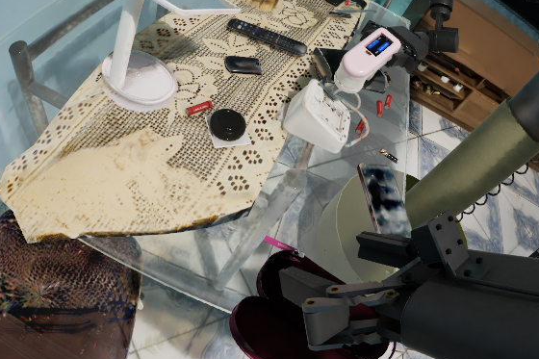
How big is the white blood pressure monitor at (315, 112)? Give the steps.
Real size ≈ 12.3 cm
Endpoints: (290, 101), (349, 127)
Size in the image = √((349 - 290)² + (127 - 101)²) = 64 px
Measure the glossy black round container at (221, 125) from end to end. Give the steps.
Real size ≈ 6.2 cm
Endpoints: (209, 125), (246, 125)
Size in the image = 246 - 209 = 37 px
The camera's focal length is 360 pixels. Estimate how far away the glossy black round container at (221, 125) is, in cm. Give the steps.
Distance from the camera = focal length × real size / size in the image = 360 × 6.2 / 37 = 60.3 cm
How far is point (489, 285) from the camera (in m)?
0.17
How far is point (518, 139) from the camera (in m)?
0.72
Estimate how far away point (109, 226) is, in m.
0.42
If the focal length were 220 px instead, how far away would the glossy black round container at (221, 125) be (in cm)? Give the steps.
Distance from the camera = focal length × real size / size in the image = 220 × 6.2 / 37 = 36.9 cm
